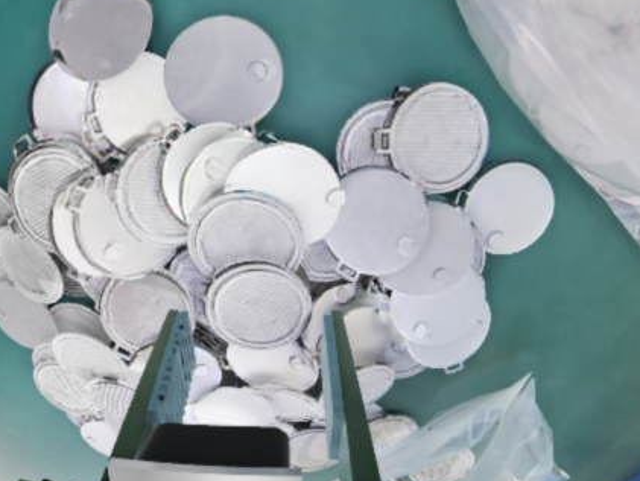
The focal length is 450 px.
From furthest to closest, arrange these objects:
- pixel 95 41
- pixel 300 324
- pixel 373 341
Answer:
pixel 373 341 > pixel 300 324 > pixel 95 41

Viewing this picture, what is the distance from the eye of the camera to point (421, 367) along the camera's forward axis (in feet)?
0.693

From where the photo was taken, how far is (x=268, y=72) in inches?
5.84

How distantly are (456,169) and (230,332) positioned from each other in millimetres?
108

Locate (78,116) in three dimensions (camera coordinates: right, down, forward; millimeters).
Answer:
(-91, -48, 151)

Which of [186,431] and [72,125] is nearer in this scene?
[186,431]

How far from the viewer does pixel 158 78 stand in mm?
147

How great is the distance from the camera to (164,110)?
0.499ft

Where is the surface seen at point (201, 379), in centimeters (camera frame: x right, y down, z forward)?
(-5.2, 6.2, 18.9)

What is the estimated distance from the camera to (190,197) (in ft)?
0.498

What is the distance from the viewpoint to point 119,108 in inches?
5.88

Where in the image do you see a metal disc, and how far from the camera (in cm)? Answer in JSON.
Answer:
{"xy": [239, 314], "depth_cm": 17.0}

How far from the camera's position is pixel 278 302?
169 millimetres

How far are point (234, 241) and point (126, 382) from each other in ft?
0.311

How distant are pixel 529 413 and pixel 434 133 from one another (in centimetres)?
13.2

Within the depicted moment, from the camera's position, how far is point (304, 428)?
0.727 feet

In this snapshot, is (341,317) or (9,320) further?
(9,320)

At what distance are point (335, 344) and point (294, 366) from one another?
0.178ft
